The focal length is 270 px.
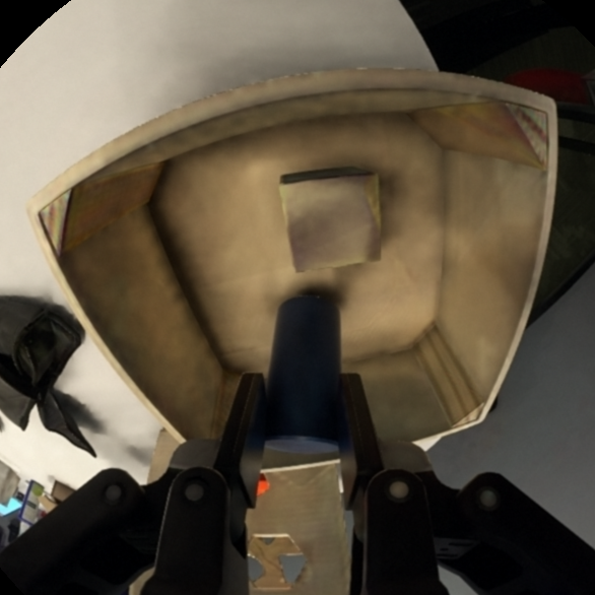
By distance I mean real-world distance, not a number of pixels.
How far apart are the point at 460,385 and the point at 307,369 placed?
0.076m

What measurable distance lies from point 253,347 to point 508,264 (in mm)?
120

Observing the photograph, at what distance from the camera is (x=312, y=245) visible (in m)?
0.082

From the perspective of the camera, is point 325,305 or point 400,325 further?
point 400,325

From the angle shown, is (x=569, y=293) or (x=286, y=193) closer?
(x=286, y=193)

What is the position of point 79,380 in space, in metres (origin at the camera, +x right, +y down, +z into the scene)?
(-0.169, 0.059, 0.156)

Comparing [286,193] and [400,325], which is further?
[400,325]

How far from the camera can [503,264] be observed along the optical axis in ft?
0.236

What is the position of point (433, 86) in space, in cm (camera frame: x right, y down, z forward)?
(2.4, -4.0, 3.6)

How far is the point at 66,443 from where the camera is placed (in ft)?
0.712

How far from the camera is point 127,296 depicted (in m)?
0.077

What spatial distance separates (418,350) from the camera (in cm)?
14.0

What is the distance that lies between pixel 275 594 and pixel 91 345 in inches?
7.37

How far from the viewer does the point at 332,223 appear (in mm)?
79

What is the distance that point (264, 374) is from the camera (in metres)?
0.149

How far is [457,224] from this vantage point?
0.096 m

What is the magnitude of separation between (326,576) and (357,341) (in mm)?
141

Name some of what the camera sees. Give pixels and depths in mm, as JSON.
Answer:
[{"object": "blue cylinder", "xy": [300, 390], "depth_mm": 84}, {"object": "black cloth", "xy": [30, 346], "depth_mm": 100}, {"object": "block", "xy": [344, 228], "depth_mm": 80}]
